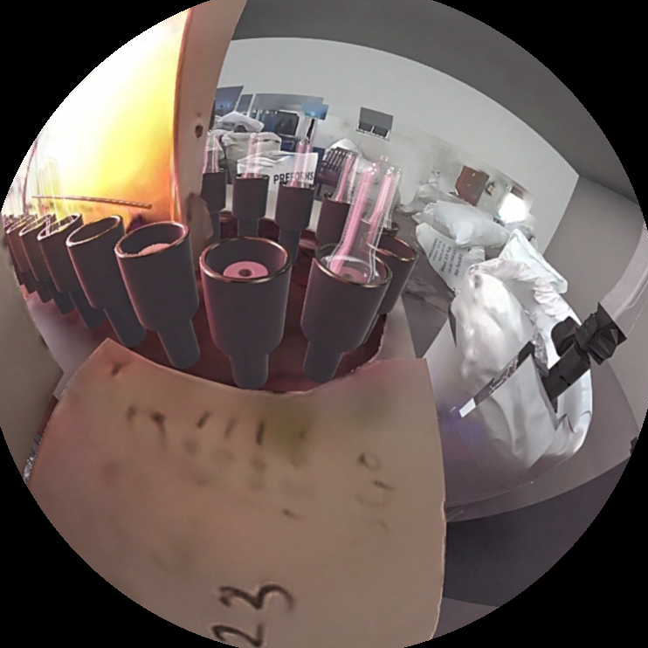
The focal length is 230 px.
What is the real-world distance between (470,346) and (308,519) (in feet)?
1.245

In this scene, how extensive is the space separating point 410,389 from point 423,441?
3.4cm

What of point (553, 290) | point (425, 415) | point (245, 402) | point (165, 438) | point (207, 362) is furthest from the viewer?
point (553, 290)

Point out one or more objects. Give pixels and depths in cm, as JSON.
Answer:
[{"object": "holder cup", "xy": [346, 306], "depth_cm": 10.2}, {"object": "clear preform", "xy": [370, 196], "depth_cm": 8.0}]

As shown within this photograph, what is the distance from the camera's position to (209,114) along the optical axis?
0.354 ft

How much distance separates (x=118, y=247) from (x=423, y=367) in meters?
0.190

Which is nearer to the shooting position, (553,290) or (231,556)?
(231,556)

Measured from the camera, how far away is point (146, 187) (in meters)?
0.113

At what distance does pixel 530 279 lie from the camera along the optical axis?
1.470 feet

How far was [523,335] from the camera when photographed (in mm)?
272

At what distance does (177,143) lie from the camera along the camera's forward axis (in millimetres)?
97

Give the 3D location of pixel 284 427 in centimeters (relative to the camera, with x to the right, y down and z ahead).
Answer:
(-1.8, 4.7, 9.7)

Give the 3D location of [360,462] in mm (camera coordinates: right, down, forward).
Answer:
(17, 64, 94)

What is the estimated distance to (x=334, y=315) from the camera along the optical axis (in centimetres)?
10.7

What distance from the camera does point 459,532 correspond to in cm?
22.5

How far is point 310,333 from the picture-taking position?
0.123m

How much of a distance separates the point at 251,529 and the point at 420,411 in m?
0.107

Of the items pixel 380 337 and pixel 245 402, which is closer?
pixel 245 402
